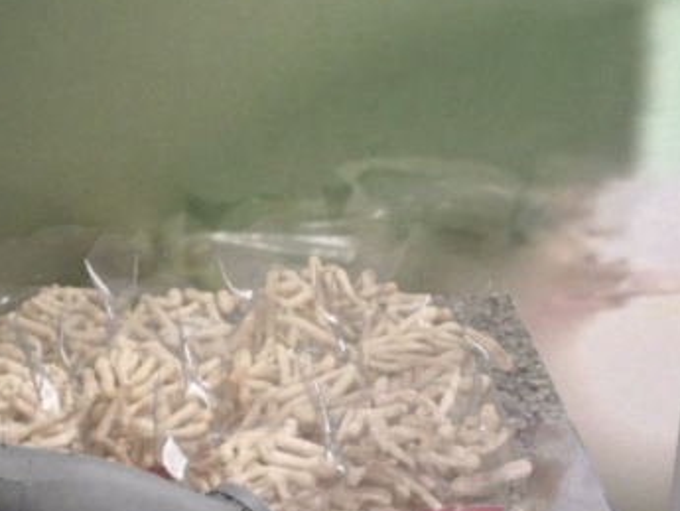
The camera sees the filled snack bag seen at column 412, row 458 at a depth of 2.28m.
The Euclidean distance from the filled snack bag seen at column 412, row 458 to the spot at column 6, row 508 measures 0.72m.
Comparing how far the spot at column 58, row 440 and the spot at column 6, row 508 are from the camera, the nearer is the spot at column 6, row 508.
The estimated depth of the spot at column 489, row 478 from the camera is 2.33m.
The z-distance from the camera to the spot at column 515, row 468 is 2.35m.
